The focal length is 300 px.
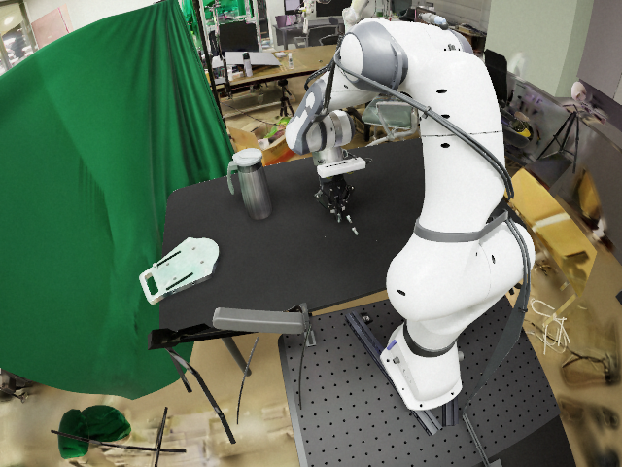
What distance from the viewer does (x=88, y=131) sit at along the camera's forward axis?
0.664m

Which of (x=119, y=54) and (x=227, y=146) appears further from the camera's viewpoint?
(x=227, y=146)

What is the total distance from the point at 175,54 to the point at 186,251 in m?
0.783

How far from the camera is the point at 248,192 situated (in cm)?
91.7

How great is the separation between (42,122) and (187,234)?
61.5 cm

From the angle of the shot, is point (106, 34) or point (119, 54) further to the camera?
point (119, 54)

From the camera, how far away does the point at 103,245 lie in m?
0.807

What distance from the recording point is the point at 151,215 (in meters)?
1.009

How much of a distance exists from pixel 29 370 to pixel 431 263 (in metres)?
1.083

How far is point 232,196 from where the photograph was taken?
110.5cm

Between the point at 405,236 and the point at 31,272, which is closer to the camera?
the point at 31,272

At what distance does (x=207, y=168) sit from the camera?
1.353 m

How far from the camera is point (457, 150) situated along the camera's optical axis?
30.1 centimetres

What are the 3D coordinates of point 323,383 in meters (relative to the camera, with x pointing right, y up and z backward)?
(0.028, -0.351, -0.637)

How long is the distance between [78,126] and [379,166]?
1088 millimetres

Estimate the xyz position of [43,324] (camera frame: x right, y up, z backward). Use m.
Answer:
(-0.789, -0.268, -0.597)

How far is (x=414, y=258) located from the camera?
14.01 inches
